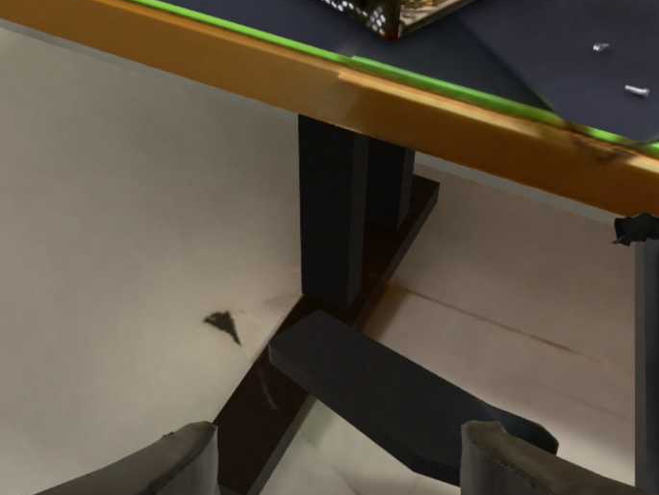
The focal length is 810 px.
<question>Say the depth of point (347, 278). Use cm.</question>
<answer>Its depth is about 122 centimetres.</answer>
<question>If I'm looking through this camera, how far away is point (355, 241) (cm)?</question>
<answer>Depth: 119 centimetres.</answer>
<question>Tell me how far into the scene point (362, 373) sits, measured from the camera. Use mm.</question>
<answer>I'd estimate 483 millimetres.</answer>
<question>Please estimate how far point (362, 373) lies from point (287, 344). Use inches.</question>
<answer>It comes to 2 inches.</answer>
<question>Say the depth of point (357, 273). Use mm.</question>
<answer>Approximately 1262 millimetres.</answer>
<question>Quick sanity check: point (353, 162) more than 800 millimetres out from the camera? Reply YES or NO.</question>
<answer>YES</answer>
